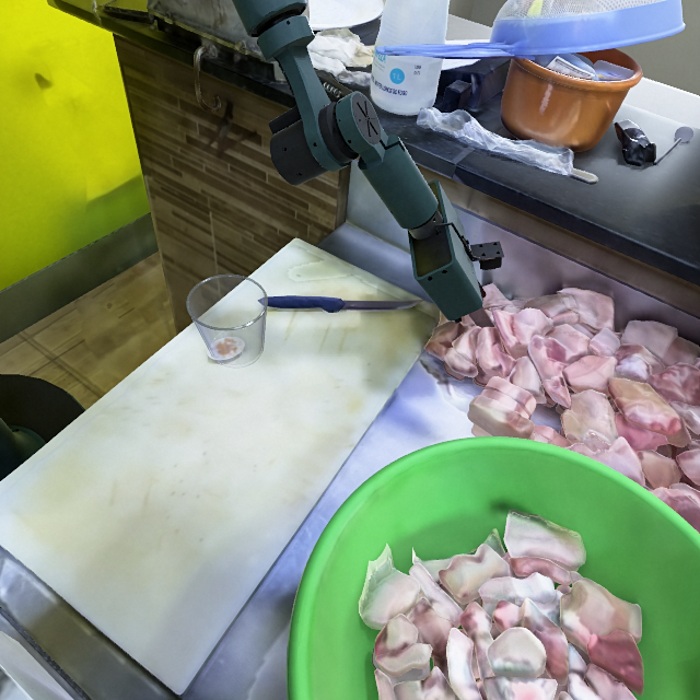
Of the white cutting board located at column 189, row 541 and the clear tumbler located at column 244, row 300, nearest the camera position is the white cutting board.
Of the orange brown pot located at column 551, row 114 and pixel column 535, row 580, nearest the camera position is pixel column 535, row 580.
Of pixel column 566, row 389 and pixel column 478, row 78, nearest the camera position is pixel column 566, row 389.
